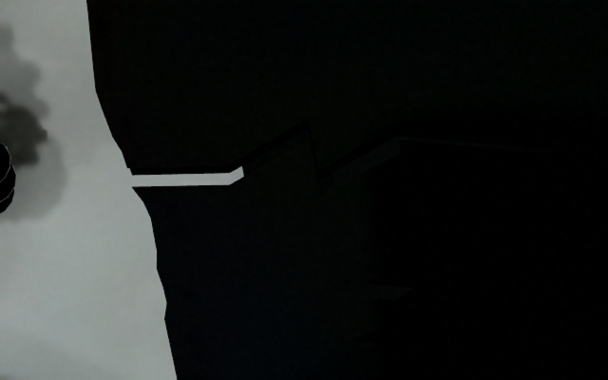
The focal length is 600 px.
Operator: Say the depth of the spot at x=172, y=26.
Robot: Approximately 3.6 in.
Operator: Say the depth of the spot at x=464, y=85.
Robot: Approximately 3.3 in.
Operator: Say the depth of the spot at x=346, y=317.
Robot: Approximately 3.6 in.
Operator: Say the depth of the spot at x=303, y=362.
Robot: Approximately 3.7 in.
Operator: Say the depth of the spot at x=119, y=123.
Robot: Approximately 3.3 in.
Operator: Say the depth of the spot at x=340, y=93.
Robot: Approximately 3.3 in.
